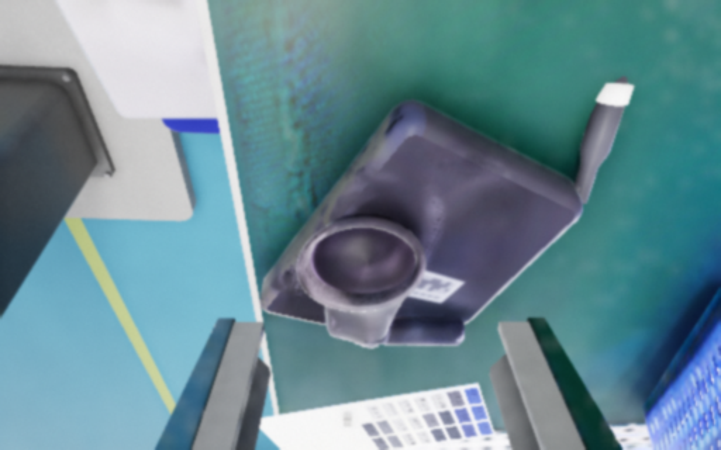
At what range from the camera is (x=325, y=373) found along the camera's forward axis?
296 mm

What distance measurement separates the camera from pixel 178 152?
0.810 meters

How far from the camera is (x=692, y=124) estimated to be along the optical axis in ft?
0.557

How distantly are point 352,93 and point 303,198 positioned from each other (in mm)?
52

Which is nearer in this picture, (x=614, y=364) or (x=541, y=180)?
(x=541, y=180)

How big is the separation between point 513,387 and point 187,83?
1.511 feet

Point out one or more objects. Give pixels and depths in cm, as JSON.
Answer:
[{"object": "white label sheet", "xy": [386, 423], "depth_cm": 34.4}]

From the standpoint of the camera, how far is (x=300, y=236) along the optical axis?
0.195m

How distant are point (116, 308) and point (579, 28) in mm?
1263

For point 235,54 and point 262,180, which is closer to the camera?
point 235,54

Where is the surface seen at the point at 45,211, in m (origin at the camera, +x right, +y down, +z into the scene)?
(-0.436, -0.019, 0.665)

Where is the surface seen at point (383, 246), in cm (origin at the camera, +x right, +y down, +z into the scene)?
(0.7, 0.7, 14.7)

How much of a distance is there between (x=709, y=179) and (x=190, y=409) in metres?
0.201

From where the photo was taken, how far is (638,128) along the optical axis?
171 mm

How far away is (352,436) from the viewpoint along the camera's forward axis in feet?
1.175

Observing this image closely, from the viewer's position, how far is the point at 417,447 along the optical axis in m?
0.376

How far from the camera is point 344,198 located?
17.0 cm

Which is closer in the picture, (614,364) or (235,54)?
(235,54)
